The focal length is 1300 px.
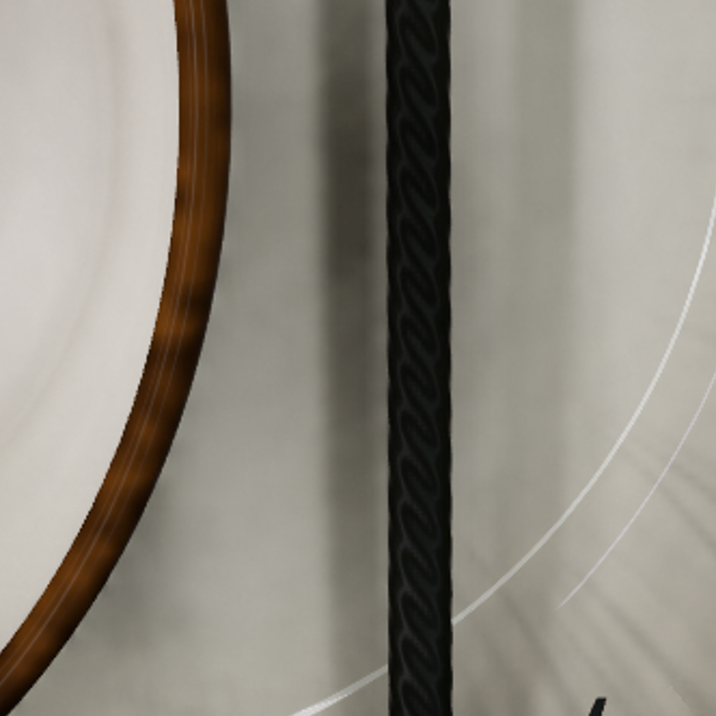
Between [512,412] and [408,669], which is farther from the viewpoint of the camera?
[512,412]

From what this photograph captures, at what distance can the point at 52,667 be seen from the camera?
15.0cm

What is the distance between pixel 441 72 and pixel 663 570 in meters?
0.059

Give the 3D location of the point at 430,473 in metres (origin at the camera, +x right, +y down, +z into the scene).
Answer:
(0.006, 0.010, 0.114)

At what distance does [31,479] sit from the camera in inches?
4.34

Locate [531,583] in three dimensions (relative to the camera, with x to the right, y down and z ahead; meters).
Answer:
(0.019, 0.025, 0.143)

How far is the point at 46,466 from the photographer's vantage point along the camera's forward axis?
10.9 centimetres

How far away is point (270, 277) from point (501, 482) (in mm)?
34

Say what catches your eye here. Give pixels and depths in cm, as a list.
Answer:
- black chopstick (432, 632): 11.7 cm

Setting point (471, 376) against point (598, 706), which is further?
point (471, 376)

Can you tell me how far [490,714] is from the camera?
14.0 cm

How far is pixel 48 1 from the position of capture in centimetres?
12.2

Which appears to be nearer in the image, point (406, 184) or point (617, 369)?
point (406, 184)

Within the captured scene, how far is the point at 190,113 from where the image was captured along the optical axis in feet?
0.245

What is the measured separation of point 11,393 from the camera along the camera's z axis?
12.4 cm

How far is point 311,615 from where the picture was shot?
148 mm

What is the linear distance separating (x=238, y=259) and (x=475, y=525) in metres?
0.040
